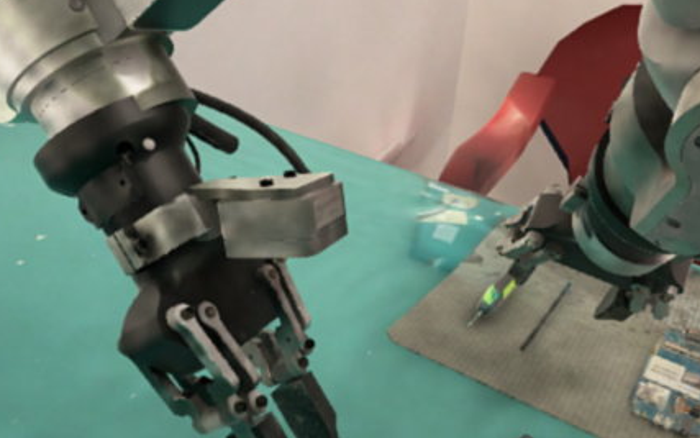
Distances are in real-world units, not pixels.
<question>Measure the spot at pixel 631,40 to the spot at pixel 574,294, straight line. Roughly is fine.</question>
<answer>81 centimetres</answer>
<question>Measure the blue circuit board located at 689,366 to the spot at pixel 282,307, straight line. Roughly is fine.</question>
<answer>33 centimetres</answer>
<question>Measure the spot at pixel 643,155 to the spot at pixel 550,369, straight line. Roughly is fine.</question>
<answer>26 centimetres</answer>
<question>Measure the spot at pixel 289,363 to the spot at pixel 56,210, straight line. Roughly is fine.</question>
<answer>41 centimetres</answer>
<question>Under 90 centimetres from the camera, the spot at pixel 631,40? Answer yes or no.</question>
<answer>no</answer>
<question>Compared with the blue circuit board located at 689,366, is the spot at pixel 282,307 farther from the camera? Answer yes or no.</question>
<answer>no</answer>
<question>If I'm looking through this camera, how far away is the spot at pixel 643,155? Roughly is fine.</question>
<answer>23 centimetres</answer>
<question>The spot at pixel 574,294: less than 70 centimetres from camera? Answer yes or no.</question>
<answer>yes</answer>
